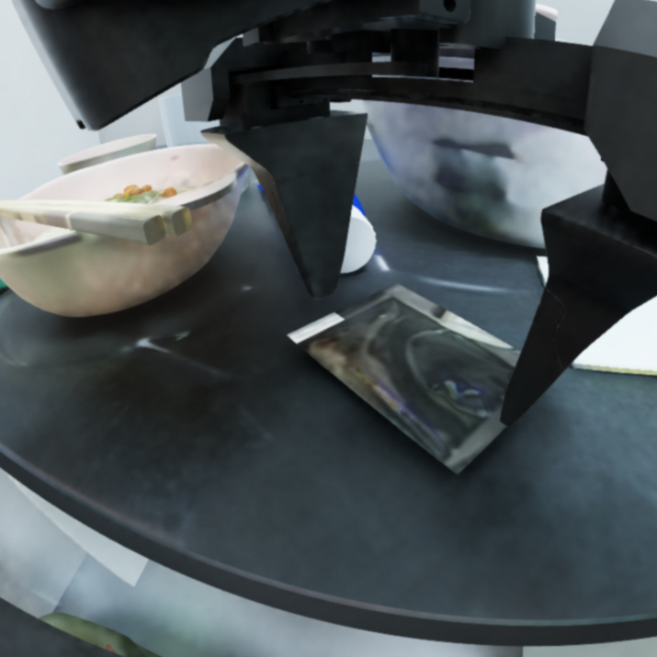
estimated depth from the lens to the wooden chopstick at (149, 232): 99 millimeters
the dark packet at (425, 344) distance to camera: 137 millimeters
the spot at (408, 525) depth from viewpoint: 91 millimeters
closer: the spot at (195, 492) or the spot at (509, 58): the spot at (509, 58)
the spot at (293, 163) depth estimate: 130 millimeters
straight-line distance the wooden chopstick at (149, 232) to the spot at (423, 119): 148 millimeters
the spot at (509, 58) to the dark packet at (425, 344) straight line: 98 millimeters
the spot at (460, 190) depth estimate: 196 millimeters
